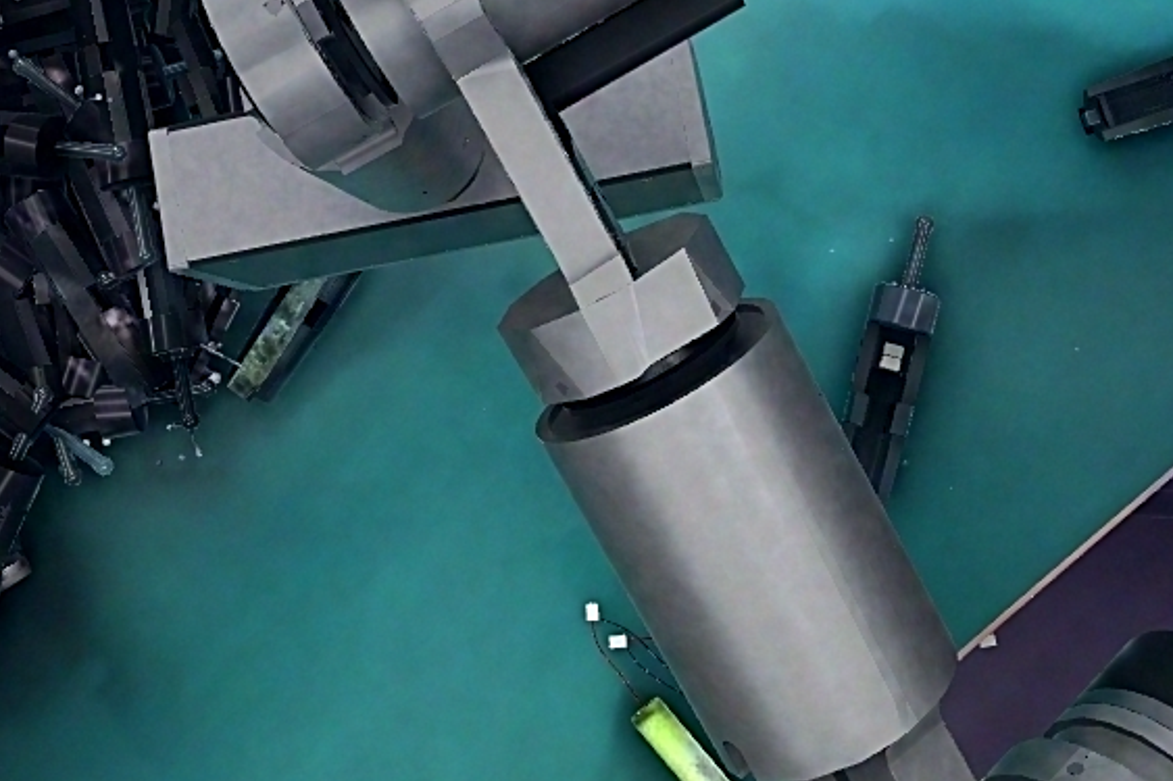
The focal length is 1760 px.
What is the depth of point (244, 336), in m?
0.736
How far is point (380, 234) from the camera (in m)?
0.510
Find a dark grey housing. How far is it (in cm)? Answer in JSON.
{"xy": [865, 415], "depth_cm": 71.0}
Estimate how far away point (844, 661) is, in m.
0.370
